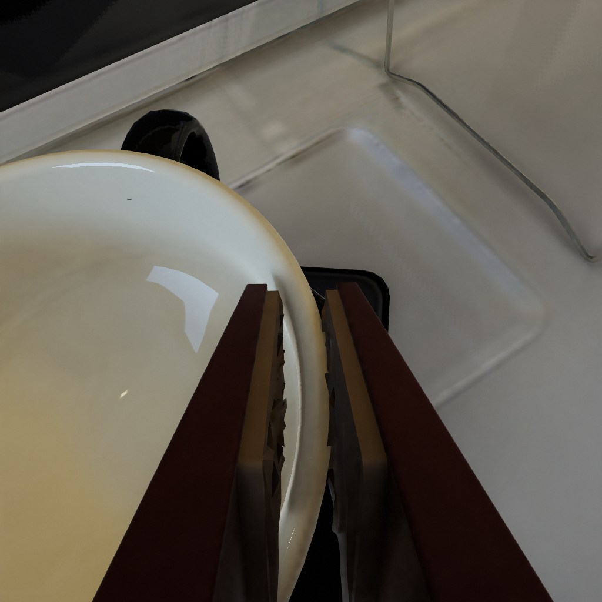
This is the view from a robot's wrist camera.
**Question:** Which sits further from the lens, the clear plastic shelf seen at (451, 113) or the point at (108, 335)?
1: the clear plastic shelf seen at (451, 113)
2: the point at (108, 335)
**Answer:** 1

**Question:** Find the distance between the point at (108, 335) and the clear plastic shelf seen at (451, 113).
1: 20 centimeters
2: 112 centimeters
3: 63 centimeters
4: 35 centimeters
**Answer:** 1

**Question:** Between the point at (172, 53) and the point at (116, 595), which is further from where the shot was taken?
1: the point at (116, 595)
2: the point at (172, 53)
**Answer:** 2

